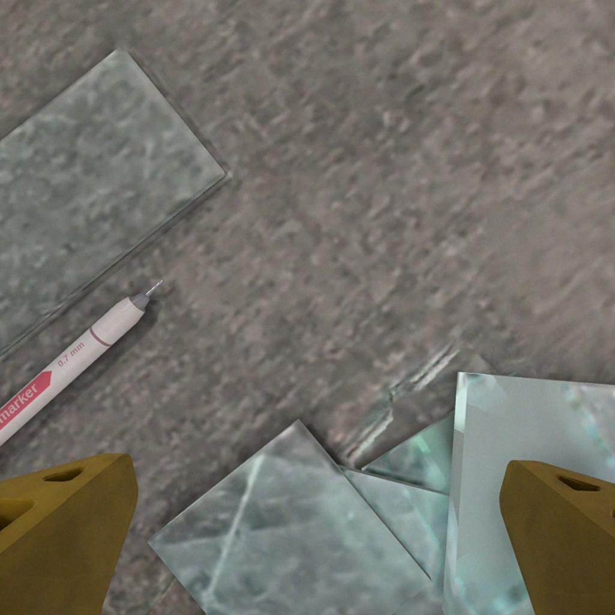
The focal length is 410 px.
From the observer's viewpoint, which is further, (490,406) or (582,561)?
(490,406)

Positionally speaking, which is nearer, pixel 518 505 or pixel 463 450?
pixel 518 505

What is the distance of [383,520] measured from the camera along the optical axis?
145 mm

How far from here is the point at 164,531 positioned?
0.478ft

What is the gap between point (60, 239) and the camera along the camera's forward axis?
0.510ft

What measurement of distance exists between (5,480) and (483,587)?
0.14m

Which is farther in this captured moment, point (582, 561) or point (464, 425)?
point (464, 425)

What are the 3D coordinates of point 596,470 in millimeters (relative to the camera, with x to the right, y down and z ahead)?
(96, 54, 137)

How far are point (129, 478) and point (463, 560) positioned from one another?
0.355 feet

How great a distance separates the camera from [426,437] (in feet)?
0.49

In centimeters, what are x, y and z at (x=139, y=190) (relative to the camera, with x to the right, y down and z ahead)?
(-6.4, -4.5, 15.6)

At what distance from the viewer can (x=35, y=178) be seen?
0.16 m

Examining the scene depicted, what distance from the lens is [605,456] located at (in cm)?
13.7

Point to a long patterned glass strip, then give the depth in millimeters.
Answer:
(72, 223), 156 millimeters

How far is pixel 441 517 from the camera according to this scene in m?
0.14

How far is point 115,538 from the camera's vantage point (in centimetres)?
8.4

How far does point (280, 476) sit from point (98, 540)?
0.07 m

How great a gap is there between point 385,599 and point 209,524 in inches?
2.59
